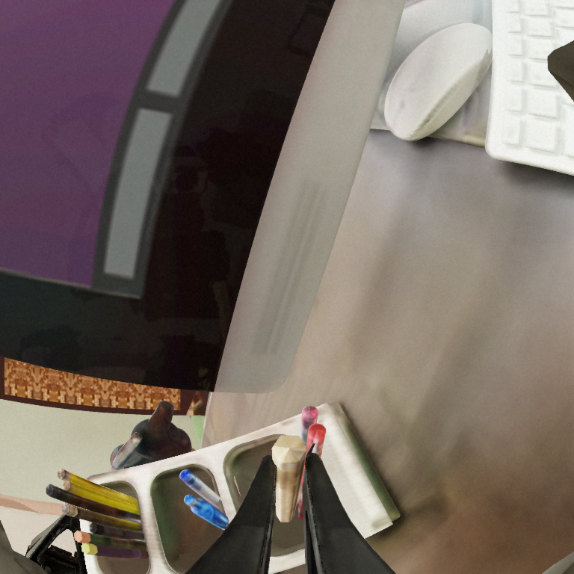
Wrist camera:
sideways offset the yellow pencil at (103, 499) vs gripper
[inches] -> 5 in to the left
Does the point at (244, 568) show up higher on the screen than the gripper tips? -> No
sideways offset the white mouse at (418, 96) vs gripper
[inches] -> 3 in to the right
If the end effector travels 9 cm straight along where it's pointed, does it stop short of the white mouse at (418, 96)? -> Yes
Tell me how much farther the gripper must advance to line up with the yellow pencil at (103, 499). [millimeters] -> 7 mm
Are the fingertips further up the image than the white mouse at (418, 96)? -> No
